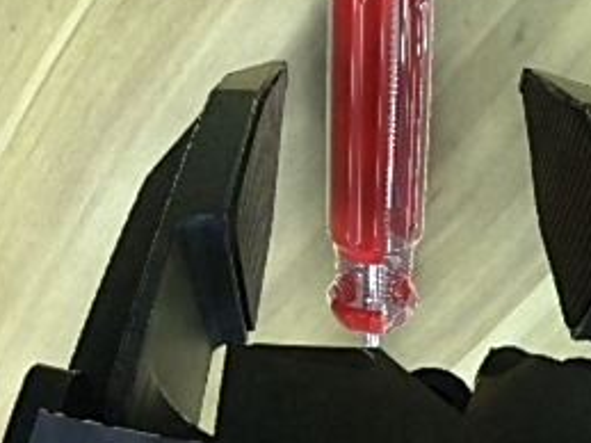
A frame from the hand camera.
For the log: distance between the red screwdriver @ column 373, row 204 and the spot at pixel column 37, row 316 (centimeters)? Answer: approximately 12 centimeters
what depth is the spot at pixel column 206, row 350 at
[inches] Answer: approximately 3 inches
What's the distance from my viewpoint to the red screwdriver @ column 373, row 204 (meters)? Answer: approximately 0.11 meters
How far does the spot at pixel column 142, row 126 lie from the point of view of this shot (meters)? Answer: approximately 0.13 meters
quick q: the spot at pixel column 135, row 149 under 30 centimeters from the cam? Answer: yes
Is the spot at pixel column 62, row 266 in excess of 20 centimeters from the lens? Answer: no
